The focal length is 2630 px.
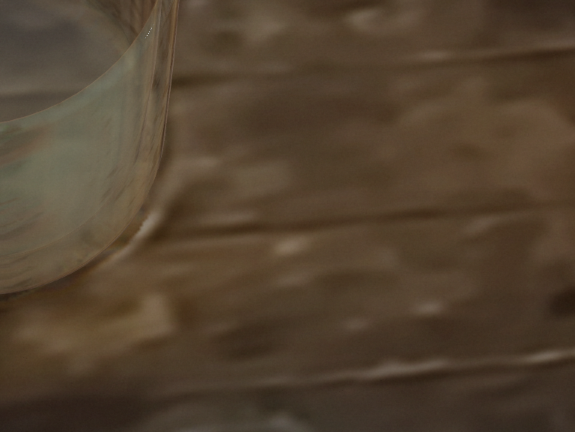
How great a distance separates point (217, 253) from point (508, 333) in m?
0.064

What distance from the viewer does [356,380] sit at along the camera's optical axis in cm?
55.0

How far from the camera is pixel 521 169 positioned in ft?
1.864

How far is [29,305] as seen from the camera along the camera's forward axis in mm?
551

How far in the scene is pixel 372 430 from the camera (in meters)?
0.547

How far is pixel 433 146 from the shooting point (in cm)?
56.9

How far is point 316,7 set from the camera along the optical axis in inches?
22.77

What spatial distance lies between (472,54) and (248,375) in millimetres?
89

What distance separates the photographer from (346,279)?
55.7 cm

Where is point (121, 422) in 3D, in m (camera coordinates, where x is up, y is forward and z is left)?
(-0.043, 0.544, 0.034)

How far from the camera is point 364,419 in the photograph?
0.547m

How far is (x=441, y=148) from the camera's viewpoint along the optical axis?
56.9 centimetres

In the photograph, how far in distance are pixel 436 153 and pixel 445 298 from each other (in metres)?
0.033

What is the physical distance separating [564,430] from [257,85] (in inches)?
3.93

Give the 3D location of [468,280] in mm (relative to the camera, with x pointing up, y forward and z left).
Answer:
(-14, 559, -38)

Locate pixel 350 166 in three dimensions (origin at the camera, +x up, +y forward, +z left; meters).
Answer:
(0.011, 0.566, -0.013)

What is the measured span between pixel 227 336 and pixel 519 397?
0.205ft
